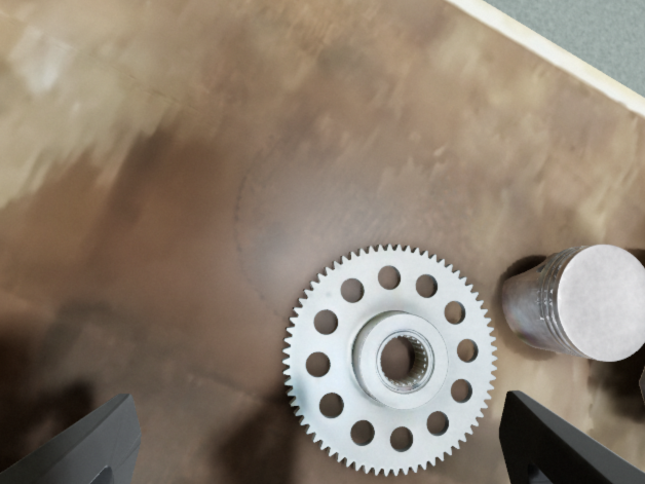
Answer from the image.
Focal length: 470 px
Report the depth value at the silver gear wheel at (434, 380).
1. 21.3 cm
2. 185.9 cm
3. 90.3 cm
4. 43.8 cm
1
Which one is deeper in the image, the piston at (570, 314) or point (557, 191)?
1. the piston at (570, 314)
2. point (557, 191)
2
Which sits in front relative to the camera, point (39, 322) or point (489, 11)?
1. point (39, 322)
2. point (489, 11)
1
